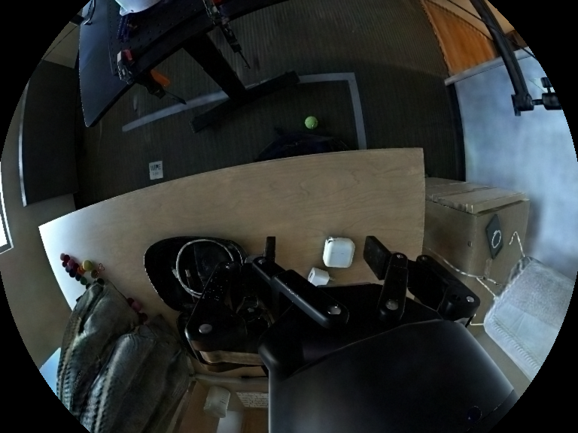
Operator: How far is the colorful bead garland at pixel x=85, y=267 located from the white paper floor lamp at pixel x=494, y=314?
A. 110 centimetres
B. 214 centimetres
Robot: A.
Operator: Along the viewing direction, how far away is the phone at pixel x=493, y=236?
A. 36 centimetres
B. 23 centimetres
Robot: A.
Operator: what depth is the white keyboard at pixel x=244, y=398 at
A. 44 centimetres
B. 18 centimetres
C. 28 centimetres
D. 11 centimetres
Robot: A.
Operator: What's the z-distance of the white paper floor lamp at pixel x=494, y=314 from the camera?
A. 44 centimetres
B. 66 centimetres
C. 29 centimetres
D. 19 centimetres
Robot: C.
